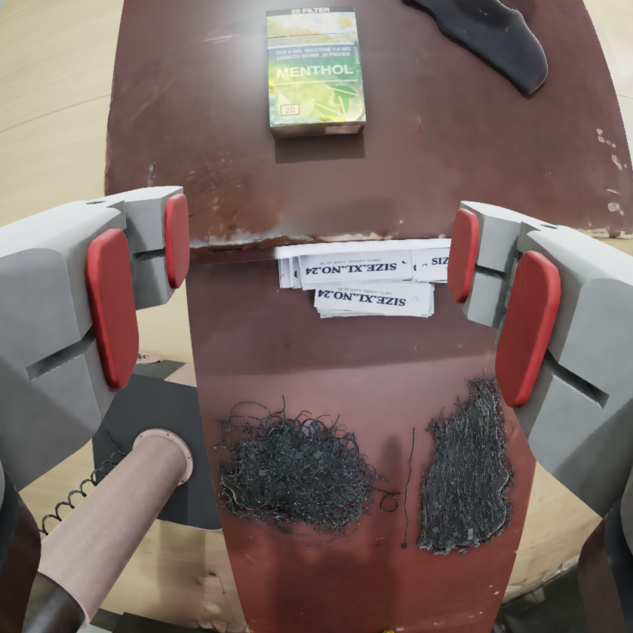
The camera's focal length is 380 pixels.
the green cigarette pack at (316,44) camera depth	8.1 in
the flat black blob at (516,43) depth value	8.5 in
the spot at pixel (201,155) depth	9.3 in
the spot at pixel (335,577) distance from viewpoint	18.3 in
